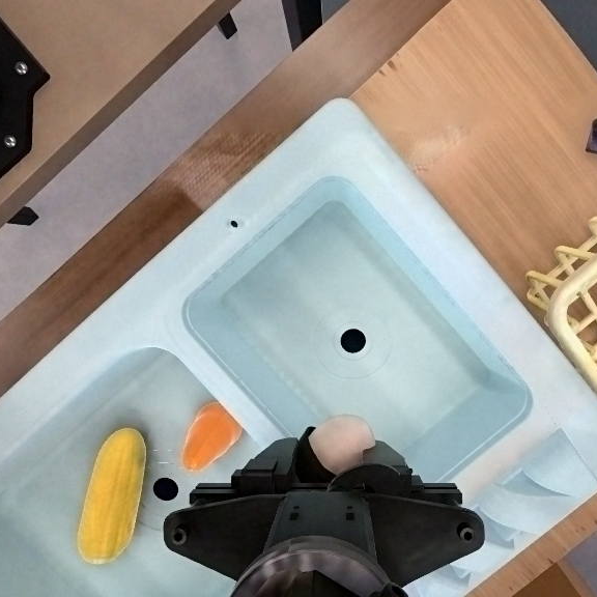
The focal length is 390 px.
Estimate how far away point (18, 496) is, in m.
0.278
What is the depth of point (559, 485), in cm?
20.0
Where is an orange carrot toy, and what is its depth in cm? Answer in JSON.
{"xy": [210, 442], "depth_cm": 23.1}
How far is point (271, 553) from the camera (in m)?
0.082
